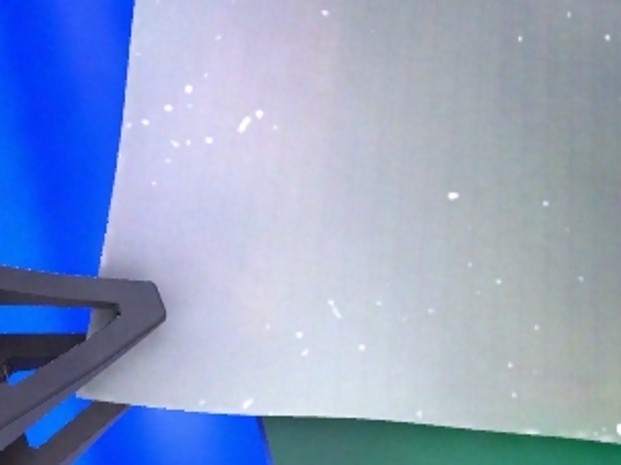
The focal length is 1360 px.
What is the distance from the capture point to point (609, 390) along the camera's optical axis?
19.05 inches

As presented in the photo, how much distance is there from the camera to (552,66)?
0.542 m

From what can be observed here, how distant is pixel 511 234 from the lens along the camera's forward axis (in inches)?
20.00

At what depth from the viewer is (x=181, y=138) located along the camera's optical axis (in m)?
0.516

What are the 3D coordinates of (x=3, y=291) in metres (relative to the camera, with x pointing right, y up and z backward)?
(-0.103, -0.020, -0.454)

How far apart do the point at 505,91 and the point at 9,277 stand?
20.7 centimetres

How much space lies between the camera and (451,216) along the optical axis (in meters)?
0.510

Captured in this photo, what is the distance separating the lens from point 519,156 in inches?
20.58

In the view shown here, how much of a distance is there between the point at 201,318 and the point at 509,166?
13.2cm

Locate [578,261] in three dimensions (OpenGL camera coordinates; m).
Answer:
(0.100, -0.011, -0.505)

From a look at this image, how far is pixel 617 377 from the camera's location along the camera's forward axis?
19.13 inches

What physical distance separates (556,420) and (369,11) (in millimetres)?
181

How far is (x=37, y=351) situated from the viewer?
0.503m

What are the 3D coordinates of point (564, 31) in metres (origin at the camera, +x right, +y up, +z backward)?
(0.102, 0.081, -0.549)

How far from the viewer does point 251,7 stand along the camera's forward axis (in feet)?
1.785

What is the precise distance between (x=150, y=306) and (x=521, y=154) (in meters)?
0.157
